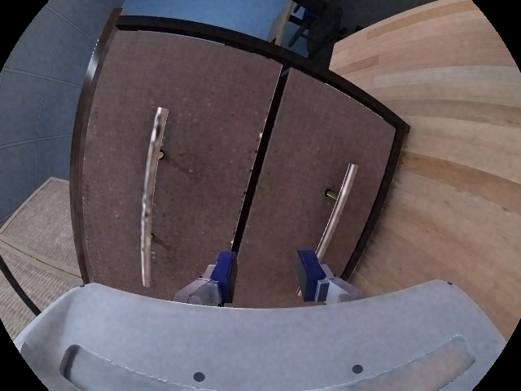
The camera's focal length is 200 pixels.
[request] How far should the end effector advance along its axis to be level with pixel column 178, row 255?
[reply] 8.0 centimeters ahead.
[request] how far to strafe and how far to raise or lower to aim at pixel column 362, row 114
[reply] 13.6 centimeters right and 13.5 centimeters up, then it's aligned.
[request] How far does pixel column 212, row 223 sit from the gripper fingertips?
[reply] 10.7 centimeters away.
[request] To get my fingers lined up with pixel column 178, row 255, which way and how far do I move sideways?
[reply] It comes to 10.6 centimeters left.
[request] Along the approach direction, how far is pixel column 362, row 114 past the fingertips?
[reply] 12.8 centimeters along the approach axis.
